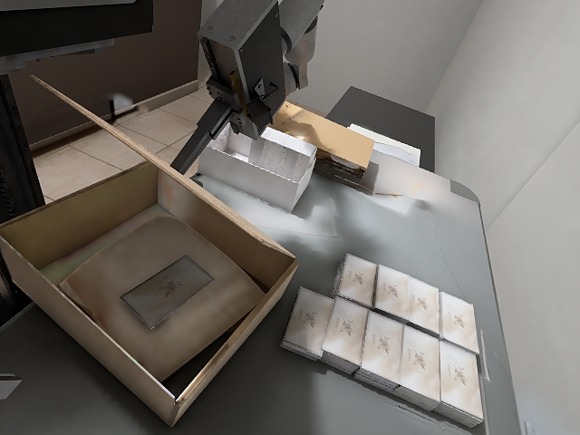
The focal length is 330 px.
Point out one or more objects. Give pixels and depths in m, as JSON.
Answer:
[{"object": "brown cardboard carton", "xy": [45, 254], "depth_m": 0.409}, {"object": "puffy cream pouch", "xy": [232, 284], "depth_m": 0.409}, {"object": "card", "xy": [150, 293], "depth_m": 0.363}]

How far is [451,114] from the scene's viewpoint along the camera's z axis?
1883 mm

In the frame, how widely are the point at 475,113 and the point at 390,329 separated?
4.268 ft

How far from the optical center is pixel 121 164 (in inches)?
81.82

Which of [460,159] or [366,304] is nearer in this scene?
[366,304]

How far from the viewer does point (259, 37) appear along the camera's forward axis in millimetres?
332

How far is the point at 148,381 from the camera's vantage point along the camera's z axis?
0.971 ft

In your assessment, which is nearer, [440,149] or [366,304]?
[366,304]

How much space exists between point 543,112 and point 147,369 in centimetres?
99.3

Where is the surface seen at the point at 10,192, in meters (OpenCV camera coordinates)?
(-0.619, -0.055, 0.738)

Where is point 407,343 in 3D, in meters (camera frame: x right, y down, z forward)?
(0.156, 0.168, 0.443)

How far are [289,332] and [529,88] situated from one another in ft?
3.360

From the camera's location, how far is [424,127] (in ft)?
6.630

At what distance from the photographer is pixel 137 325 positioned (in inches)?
13.73

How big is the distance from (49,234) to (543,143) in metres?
0.949

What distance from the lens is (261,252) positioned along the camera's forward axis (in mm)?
453

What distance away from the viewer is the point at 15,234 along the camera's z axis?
14.13 inches

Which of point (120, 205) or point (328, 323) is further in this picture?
point (120, 205)
